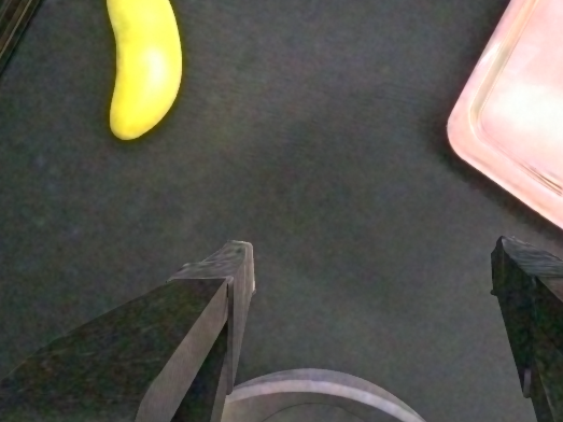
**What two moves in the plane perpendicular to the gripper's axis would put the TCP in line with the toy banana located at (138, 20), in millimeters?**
It's 106 millimeters left and 10 millimeters up.

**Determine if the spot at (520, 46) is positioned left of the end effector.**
no

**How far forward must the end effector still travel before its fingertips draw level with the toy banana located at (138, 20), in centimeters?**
15.3 centimeters forward.

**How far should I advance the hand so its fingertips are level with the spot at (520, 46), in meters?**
It's 0.181 meters.

